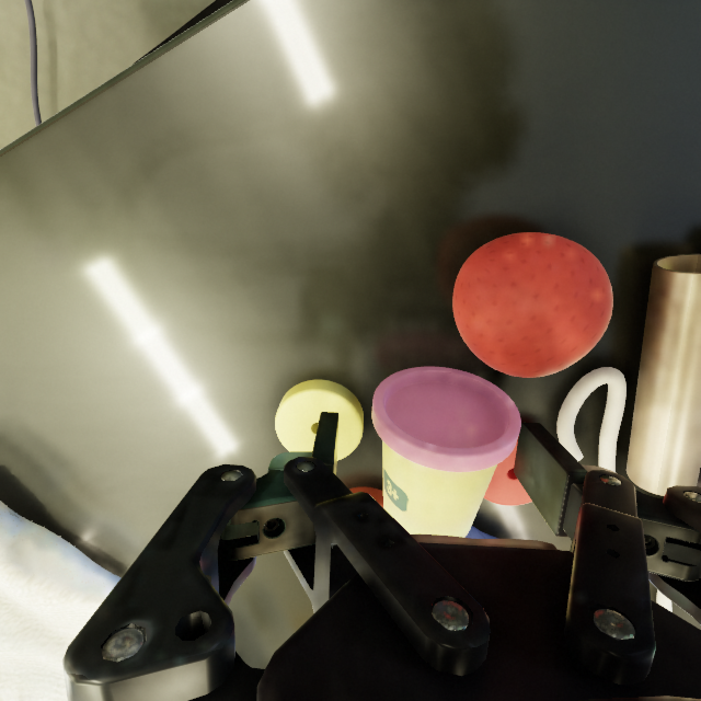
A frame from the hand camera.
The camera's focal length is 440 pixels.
<question>What's the range from the camera to the red toy fruit at pixel x=556, y=317?</question>
<answer>About 12 centimetres.</answer>
<question>Need depth of the point at x=2, y=314 from the camera.</question>
<answer>About 18 centimetres.</answer>
<question>How much larger is the depth of the point at x=73, y=251 than that of the point at x=222, y=684?</question>
<answer>About 10 centimetres.</answer>
<question>Range to the point at x=470, y=119?</question>
<answer>About 14 centimetres.</answer>
<question>depth from camera for the point at x=550, y=310</question>
<answer>About 12 centimetres.</answer>
